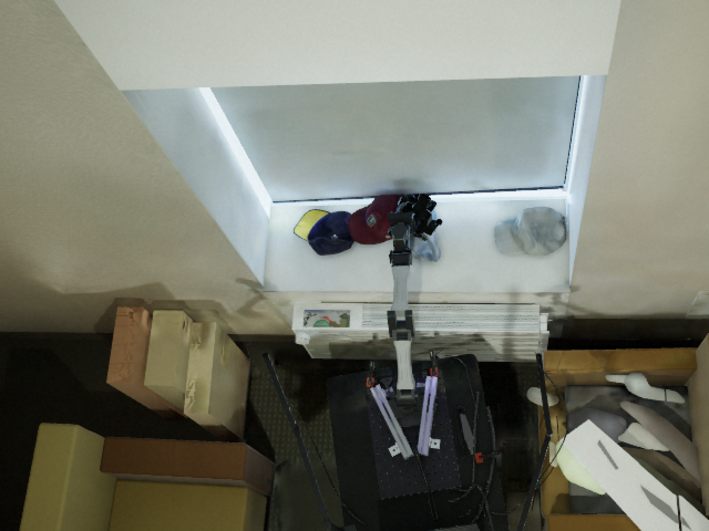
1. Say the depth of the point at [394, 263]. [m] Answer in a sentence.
From the viewpoint of this photo, the point at [394, 263] is 3.5m away.
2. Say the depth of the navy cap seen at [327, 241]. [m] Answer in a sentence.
From the viewpoint of this photo, the navy cap seen at [327, 241] is 3.9m away.
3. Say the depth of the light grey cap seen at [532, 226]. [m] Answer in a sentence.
From the viewpoint of this photo, the light grey cap seen at [532, 226] is 3.8m away.
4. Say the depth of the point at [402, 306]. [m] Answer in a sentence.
From the viewpoint of this photo, the point at [402, 306] is 3.4m away.
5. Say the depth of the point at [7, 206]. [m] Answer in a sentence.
From the viewpoint of this photo, the point at [7, 206] is 3.2m away.
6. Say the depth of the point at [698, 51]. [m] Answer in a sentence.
From the viewpoint of this photo, the point at [698, 51] is 2.2m away.
